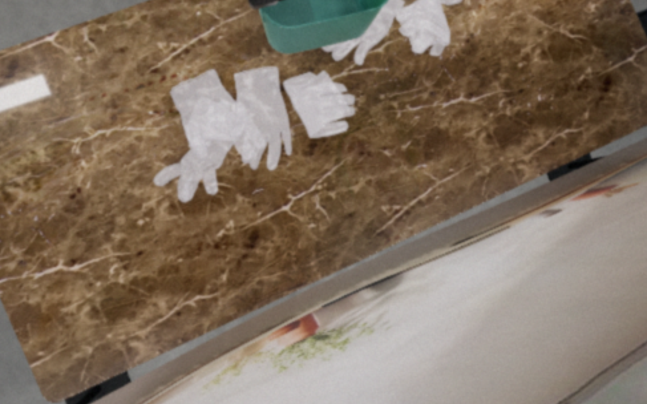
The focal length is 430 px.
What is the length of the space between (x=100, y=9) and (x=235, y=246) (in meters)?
1.274

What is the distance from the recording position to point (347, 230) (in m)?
0.950

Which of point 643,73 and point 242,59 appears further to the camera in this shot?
point 643,73

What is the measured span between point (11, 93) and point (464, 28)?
100.4 cm

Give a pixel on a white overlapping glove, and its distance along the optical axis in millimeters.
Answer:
(206, 110), 914 millimeters

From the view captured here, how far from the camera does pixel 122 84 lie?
2.972ft

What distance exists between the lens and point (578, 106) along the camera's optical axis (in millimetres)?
1045

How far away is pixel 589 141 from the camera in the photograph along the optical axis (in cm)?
104.3

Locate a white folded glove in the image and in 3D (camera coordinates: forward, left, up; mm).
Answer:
[419, 23], at (993, -224, 417)

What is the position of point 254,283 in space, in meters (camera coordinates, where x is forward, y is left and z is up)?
(0.917, 0.148, -0.175)

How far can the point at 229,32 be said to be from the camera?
942mm

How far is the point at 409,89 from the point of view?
0.990 metres

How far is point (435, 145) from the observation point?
0.990 metres

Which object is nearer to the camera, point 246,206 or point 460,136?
point 246,206

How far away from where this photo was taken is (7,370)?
59.51 inches

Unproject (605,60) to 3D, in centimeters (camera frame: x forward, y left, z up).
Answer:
(106.3, -70.6, 35.5)

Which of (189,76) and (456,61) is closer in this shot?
(189,76)

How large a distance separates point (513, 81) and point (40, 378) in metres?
1.215

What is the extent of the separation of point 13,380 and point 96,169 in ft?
3.670
